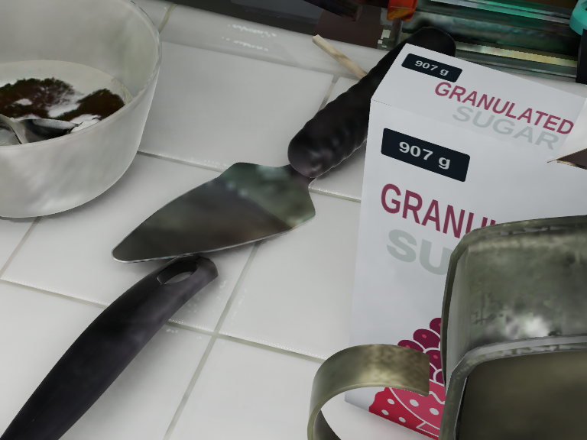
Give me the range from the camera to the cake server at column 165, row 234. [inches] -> around 23.3 inches
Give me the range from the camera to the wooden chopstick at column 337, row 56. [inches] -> around 28.4 inches
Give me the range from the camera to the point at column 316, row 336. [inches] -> around 22.3 inches
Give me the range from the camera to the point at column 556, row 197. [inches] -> around 16.3 inches
